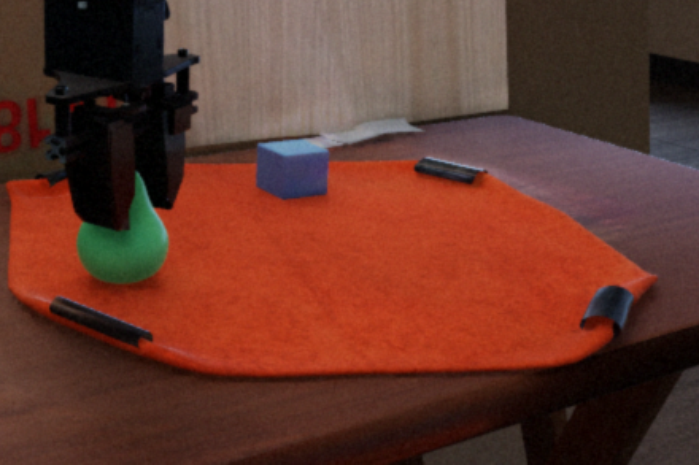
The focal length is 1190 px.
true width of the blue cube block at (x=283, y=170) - 0.04 m.
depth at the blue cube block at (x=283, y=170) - 0.66 m.
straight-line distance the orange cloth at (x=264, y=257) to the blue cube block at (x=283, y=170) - 0.10 m.
